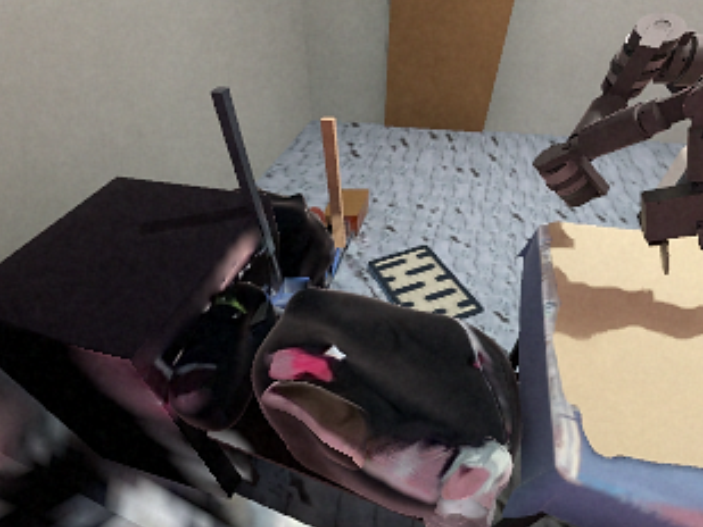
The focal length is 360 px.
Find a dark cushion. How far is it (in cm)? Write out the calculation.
Location: (335, 421)
Edges: (262, 401), (365, 453)
Size in the image = sqrt((365 - 262)**2 + (453 - 401)**2) = 115 px
Actual size ~ 19.2 cm
Distance from the camera = focal length * actual size / size in the image = 360 * 19.2 / 115 = 60.1 cm
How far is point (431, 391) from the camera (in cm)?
69.1
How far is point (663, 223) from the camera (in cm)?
64.1
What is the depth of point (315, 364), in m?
0.696
